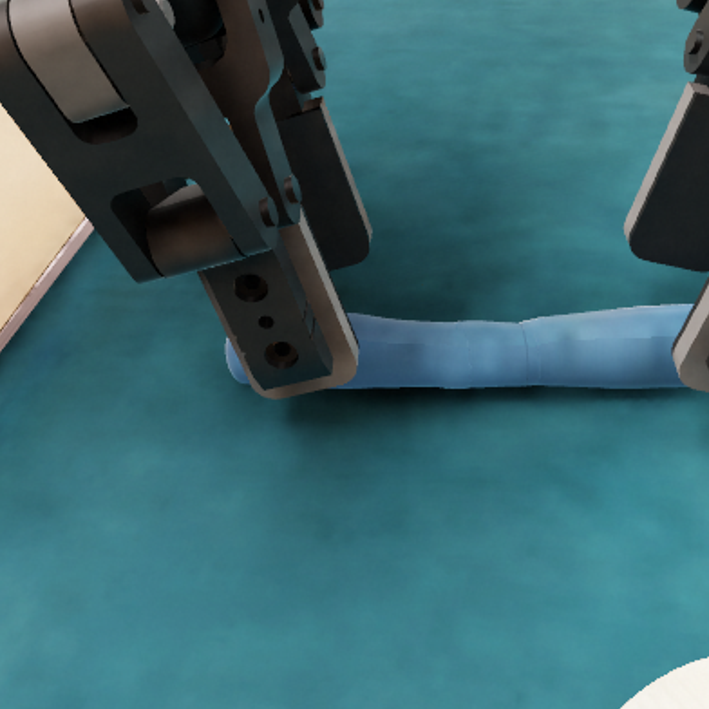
- At what distance from the camera does point (x=626, y=503) appear?
- 257 mm.
- Between point (x=136, y=324) and point (x=149, y=46), what's closest to the camera?
- Point (x=149, y=46).
- Figure out whether point (x=581, y=489) or point (x=120, y=270) is nearer the camera.
- Point (x=581, y=489).
- How far are point (x=31, y=279) and point (x=194, y=322) from each other?
- 44 mm.
- camera to point (x=31, y=279) distance pls
- 325 mm.
- How far away does point (x=194, y=322) sit from the point where this was shot?
- 314 mm.
- Distance, point (x=136, y=324) to point (x=149, y=46)?
- 133 mm.
